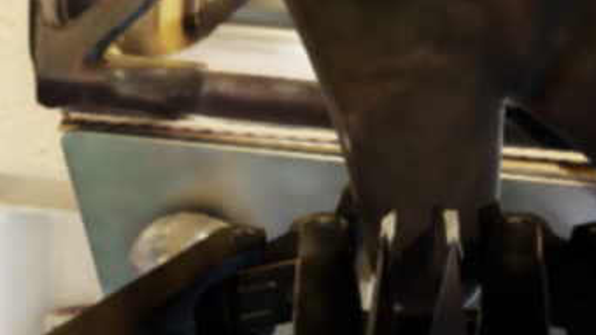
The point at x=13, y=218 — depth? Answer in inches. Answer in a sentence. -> From where the picture was taken, the point at x=13, y=218 is about 16.4 inches away.
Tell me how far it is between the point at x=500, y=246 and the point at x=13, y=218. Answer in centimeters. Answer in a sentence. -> The point at x=500, y=246 and the point at x=13, y=218 are 38.7 centimeters apart.
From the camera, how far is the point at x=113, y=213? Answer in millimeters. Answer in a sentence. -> The z-distance from the camera to the point at x=113, y=213 is 232 millimeters.
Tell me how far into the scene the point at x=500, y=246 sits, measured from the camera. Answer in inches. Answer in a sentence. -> Measured from the camera, the point at x=500, y=246 is 4.3 inches away.
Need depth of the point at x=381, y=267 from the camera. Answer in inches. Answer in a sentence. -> The point at x=381, y=267 lies at roughly 3.2 inches from the camera.
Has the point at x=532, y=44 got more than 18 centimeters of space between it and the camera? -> no
